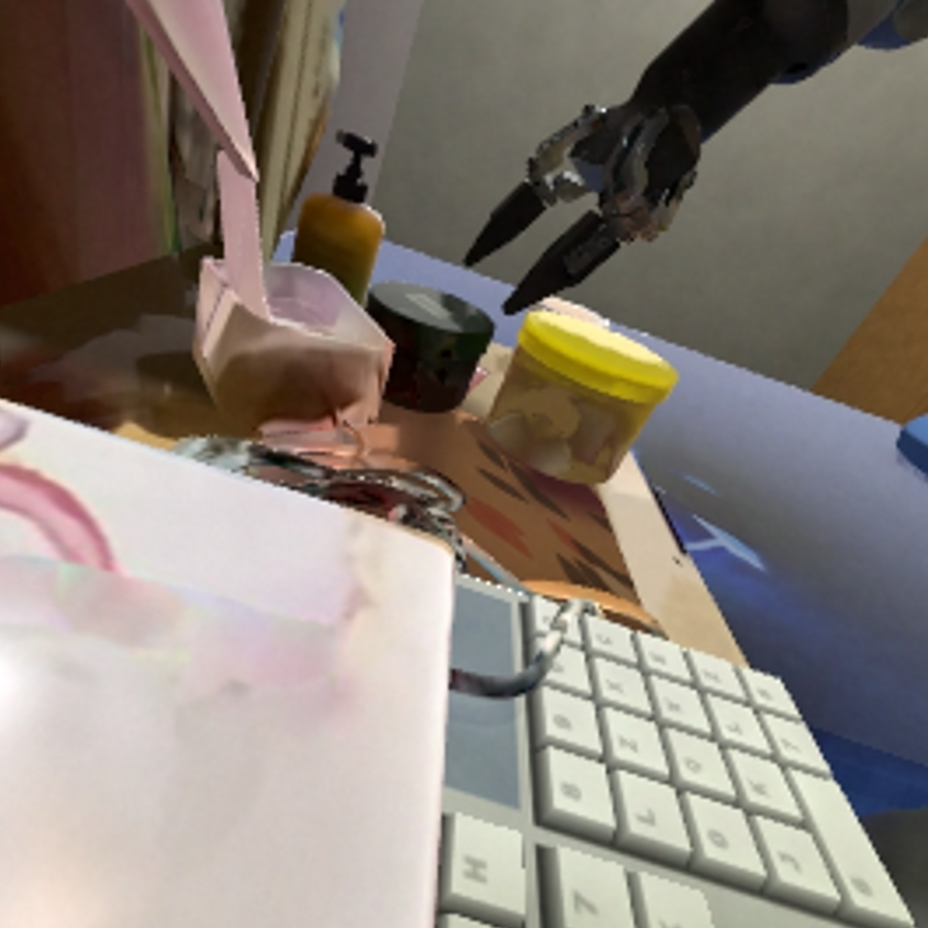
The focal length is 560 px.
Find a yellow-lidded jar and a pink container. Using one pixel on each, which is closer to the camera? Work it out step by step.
Yellow-lidded jar: at (544, 407), depth ≈ 31.4 cm
Pink container: at (288, 369), depth ≈ 25.7 cm
Compare the depths: 25.7 < 31.4
Closer: pink container
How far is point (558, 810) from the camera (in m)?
0.132
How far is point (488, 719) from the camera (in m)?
0.153
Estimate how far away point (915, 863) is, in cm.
26.0
